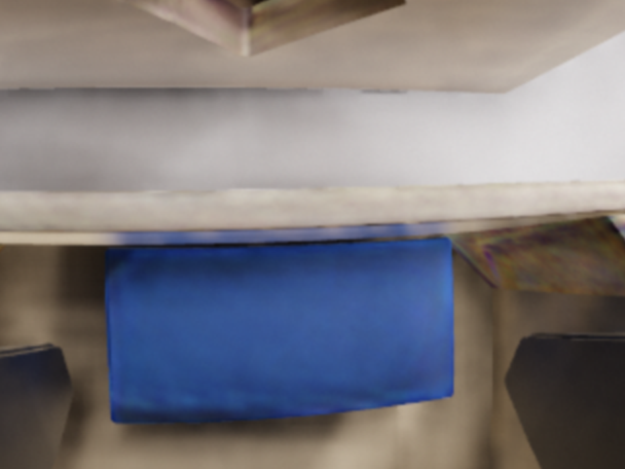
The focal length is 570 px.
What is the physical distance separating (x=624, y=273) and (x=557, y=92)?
7.8 cm

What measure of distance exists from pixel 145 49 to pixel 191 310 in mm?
46

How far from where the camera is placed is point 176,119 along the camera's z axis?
120 millimetres

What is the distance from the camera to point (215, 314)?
8.8 cm

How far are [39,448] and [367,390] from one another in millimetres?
52

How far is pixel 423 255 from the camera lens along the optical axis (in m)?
0.10

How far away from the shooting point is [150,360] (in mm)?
86

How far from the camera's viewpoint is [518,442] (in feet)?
0.39

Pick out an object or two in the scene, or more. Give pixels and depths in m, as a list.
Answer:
- blue block [281, 333]: 0.091 m

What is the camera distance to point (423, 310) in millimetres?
96

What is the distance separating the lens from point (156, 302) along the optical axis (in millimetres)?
86

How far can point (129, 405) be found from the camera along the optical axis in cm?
8.5

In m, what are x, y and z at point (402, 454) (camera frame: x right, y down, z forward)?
(0.021, 0.051, 0.125)

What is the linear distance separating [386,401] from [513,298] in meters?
0.04

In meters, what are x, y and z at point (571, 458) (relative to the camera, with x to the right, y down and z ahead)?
(0.038, 0.033, 0.074)
